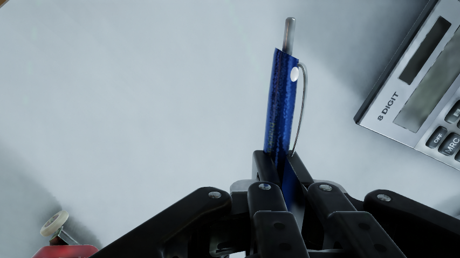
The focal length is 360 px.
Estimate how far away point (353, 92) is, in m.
0.23
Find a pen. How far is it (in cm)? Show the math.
Pixel: (289, 71)
Edge pixels: (267, 99), (305, 104)
Size in pixels = sqrt((305 - 267)^2 + (104 - 99)^2) = 38 px
Physical size ≈ 1.6 cm
Distance = focal length * physical size / size in pixels = 360 * 1.6 / 38 = 15.2 cm
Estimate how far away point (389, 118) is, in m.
0.21
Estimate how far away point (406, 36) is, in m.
0.19
